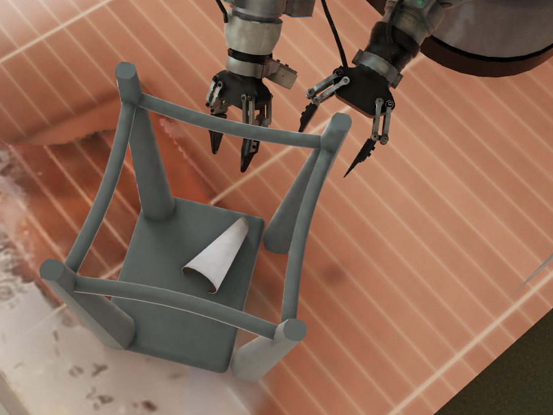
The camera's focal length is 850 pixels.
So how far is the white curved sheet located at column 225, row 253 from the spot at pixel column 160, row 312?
It comes to 11.9 cm.

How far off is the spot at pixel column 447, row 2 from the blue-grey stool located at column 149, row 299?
55.1 cm or so.

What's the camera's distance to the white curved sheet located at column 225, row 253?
Close to 116.3 cm.

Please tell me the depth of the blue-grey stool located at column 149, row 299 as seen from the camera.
It's about 91.7 cm away.

